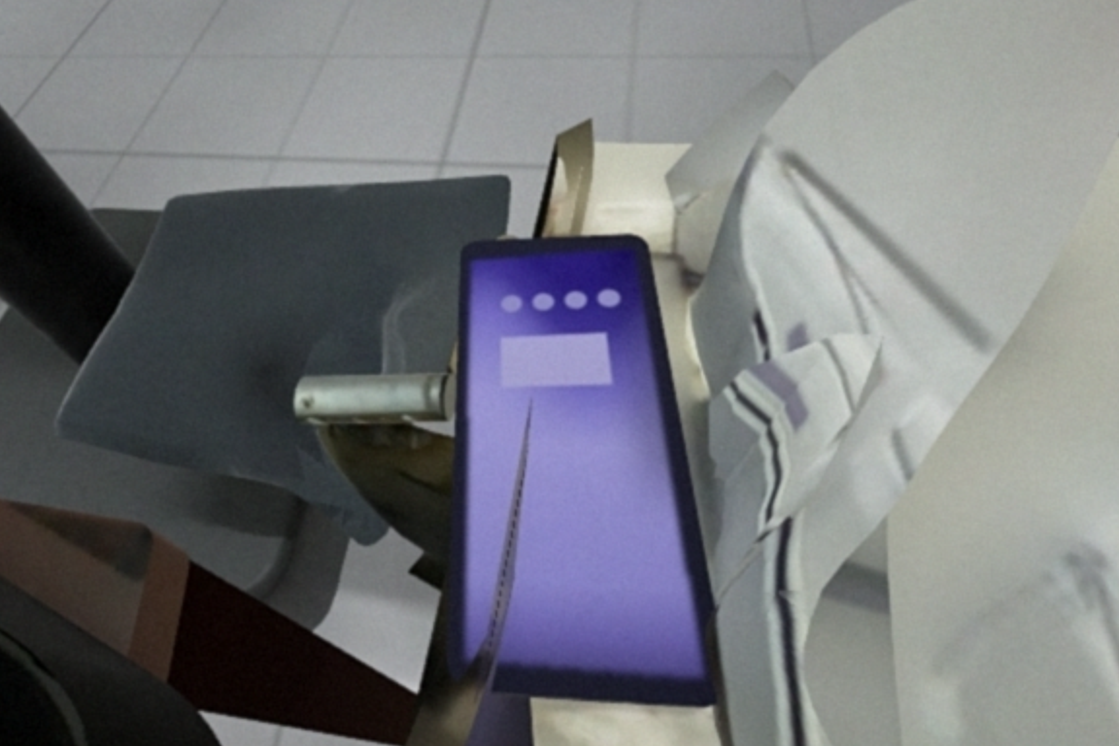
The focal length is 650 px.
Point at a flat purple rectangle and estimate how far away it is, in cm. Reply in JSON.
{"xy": [642, 541], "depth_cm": 19.6}
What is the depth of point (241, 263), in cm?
59.5
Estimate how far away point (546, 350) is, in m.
0.24
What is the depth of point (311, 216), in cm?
58.4
